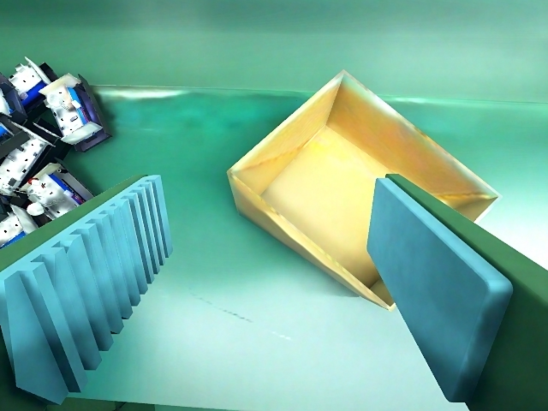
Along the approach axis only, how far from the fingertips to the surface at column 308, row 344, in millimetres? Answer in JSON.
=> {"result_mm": 169}
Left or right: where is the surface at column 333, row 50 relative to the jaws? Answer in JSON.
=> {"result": "right"}
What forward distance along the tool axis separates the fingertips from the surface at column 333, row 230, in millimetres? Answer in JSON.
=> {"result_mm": 231}
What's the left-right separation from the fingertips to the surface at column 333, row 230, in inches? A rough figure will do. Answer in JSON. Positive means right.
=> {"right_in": 3}
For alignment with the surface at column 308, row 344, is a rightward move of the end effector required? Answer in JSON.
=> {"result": true}
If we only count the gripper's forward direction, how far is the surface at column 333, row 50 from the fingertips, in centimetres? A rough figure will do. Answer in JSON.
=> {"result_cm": 38}
